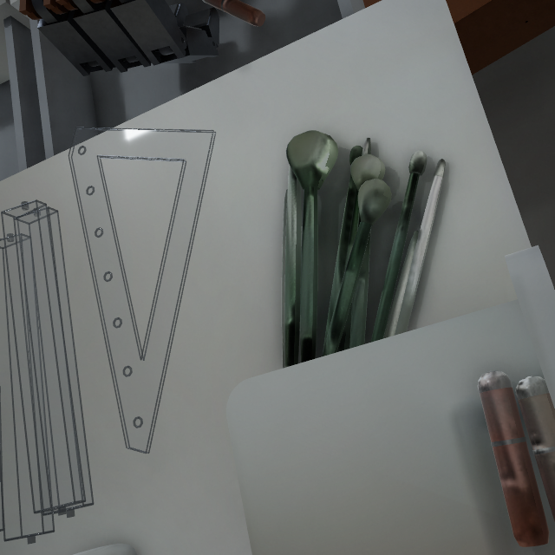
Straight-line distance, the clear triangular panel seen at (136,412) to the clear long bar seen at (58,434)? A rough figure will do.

About 7 cm apart.

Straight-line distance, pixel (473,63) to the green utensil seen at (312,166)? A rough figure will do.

About 68 cm apart.

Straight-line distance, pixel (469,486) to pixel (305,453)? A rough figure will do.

About 8 cm apart.

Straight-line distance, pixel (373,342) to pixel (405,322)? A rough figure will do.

About 10 cm apart.

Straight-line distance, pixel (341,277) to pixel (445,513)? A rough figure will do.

About 19 cm apart.

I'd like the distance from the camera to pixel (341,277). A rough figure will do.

46 cm from the camera.

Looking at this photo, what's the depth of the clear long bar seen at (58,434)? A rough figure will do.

It's 52 cm away.

